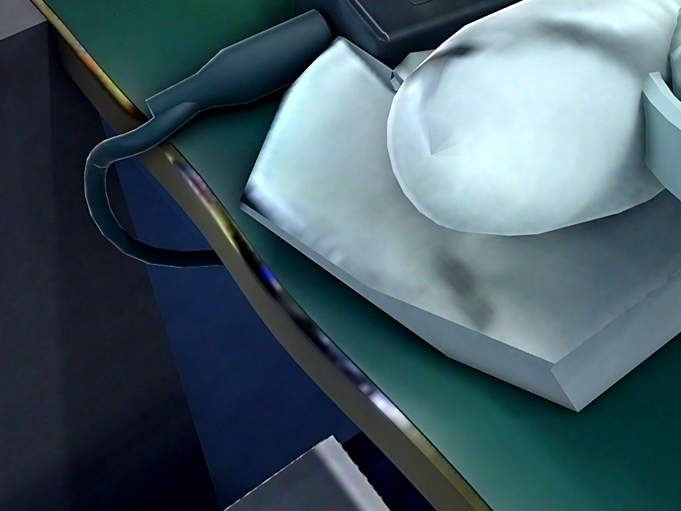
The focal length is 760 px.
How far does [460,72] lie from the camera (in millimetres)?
121

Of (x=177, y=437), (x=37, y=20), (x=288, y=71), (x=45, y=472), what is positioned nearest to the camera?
(x=288, y=71)

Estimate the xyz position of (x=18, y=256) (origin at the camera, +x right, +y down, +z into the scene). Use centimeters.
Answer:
(-12.5, 0.0, 29.6)

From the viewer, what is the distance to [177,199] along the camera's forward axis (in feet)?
0.722

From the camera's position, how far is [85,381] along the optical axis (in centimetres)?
39.3

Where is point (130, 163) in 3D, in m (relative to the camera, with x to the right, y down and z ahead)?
(-0.320, -0.140, 1.159)

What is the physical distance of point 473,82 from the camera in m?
0.120

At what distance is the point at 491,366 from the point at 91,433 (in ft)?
1.085

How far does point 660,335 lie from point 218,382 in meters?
0.841

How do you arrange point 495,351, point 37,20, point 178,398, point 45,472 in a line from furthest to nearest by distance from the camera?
point 178,398 > point 45,472 > point 37,20 > point 495,351

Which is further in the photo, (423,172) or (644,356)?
(644,356)

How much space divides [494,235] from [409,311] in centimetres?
2.5

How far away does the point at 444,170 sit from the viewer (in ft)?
0.405

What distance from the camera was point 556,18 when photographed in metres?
0.129

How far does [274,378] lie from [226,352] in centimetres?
7.4

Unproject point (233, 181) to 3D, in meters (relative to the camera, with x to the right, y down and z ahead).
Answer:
(-0.028, -0.019, 0.199)

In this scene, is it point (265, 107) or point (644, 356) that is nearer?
point (644, 356)

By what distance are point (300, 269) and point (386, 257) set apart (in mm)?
29

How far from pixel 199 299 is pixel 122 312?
671 mm

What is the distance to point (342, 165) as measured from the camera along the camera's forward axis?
17.7cm

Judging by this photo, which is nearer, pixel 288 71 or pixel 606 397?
pixel 606 397

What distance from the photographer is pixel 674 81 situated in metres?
0.133

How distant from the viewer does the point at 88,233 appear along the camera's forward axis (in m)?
0.314
